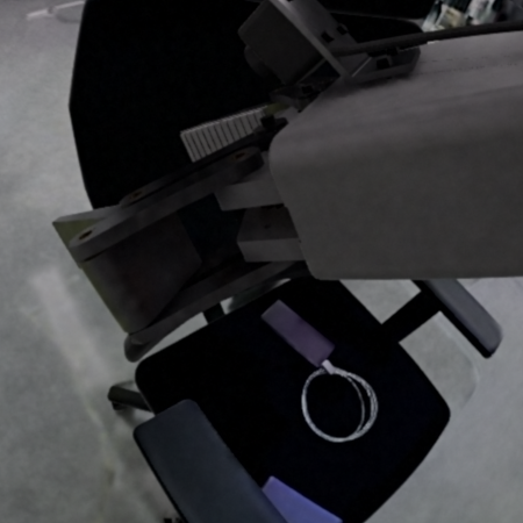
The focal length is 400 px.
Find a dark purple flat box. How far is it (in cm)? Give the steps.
Position in the image: (289, 326)
Edge pixels: (268, 309), (327, 357)
Apparent size = sqrt((327 - 268)^2 + (357 - 309)^2) = 76 px
Real size: about 15.0 cm
Distance = focal length * real size / apparent size = 400 * 15.0 / 76 = 78.9 cm
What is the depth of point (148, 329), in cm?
10.2
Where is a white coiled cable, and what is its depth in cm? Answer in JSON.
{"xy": [328, 367], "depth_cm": 71.1}
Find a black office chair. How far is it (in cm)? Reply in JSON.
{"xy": [219, 378], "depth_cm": 66.6}
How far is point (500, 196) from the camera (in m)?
0.064
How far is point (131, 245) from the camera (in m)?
0.101
